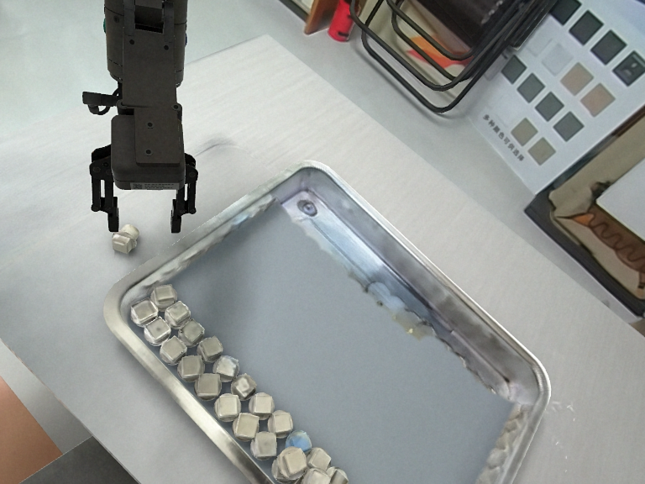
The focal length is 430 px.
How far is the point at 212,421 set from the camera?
395 millimetres

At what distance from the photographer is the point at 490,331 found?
560 mm

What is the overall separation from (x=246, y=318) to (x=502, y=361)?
0.339m

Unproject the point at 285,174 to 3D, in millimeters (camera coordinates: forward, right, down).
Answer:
(568, -48, -89)

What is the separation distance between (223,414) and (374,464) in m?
0.175

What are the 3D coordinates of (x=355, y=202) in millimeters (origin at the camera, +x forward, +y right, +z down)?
(588, 45, -54)

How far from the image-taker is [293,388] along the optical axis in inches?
18.84

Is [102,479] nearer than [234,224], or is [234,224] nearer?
[234,224]

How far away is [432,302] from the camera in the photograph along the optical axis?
58.9 cm

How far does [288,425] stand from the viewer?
430 mm

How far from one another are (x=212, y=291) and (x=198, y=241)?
63mm

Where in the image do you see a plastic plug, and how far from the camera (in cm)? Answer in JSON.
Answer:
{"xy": [128, 234], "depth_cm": 48.6}

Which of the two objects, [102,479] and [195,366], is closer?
[195,366]

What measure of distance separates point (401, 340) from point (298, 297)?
0.143 m

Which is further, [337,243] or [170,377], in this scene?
[337,243]

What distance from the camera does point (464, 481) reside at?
48.8 cm

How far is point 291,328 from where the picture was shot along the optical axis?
51.3 centimetres

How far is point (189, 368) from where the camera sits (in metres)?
0.427
